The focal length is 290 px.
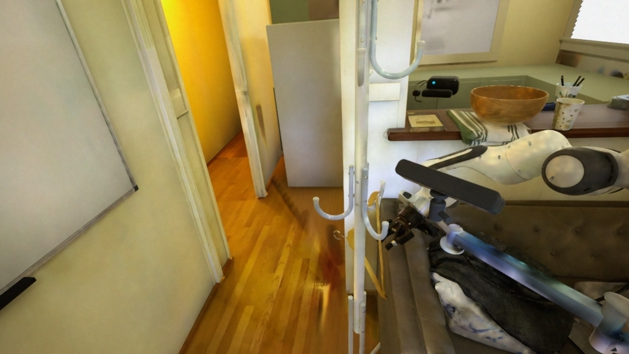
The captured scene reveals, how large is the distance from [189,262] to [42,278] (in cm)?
81.5

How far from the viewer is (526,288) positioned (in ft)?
3.252

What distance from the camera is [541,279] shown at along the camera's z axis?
1.338 ft

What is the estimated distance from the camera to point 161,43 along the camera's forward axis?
1.448 meters

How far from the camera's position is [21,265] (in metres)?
0.827

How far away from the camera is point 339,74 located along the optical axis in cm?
244.7

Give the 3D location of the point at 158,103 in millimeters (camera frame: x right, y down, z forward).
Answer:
(-752, -352, 1412)

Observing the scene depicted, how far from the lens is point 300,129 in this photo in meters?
2.719

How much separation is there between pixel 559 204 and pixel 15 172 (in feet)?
6.736

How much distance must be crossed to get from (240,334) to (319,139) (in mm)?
1717

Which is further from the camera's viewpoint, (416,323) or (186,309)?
(186,309)

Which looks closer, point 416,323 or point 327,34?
point 416,323

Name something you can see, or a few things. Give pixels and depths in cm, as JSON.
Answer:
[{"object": "wooden bowl", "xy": [530, 103], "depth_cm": 111.5}, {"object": "wooden clothes hanger", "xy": [383, 291], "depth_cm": 112.9}, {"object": "white cup", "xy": [568, 109], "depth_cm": 113.5}, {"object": "white coat rack", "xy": [364, 35], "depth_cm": 69.7}]

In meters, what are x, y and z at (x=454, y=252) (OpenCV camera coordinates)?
(0.246, 0.133, 0.515)

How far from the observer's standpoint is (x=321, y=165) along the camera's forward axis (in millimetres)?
2871

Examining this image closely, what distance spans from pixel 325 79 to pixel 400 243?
181.0 centimetres

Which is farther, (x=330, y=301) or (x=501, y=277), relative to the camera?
(x=330, y=301)

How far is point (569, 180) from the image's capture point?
0.606 m
